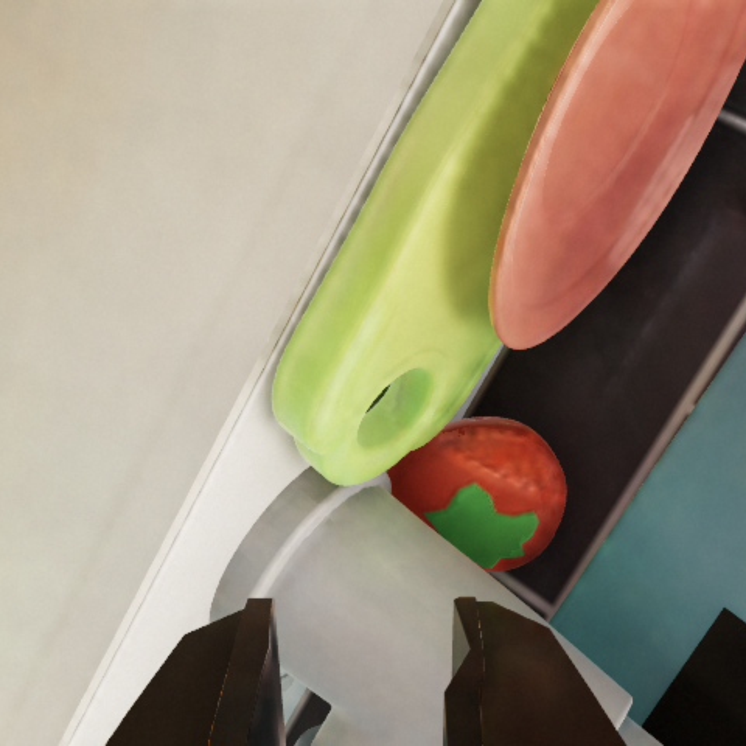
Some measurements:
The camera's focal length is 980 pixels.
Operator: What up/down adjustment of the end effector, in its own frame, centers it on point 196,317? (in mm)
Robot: 19 millimetres up
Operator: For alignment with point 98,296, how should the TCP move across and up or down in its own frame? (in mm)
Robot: 49 millimetres left, then 19 millimetres up
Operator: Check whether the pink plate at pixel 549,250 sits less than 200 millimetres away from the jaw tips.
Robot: Yes
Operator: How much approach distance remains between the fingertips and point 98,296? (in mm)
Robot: Approx. 68 millimetres
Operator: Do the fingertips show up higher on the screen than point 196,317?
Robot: No
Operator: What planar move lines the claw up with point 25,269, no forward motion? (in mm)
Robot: 64 millimetres left, then 21 millimetres up
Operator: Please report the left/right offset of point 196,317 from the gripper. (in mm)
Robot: 30 millimetres left
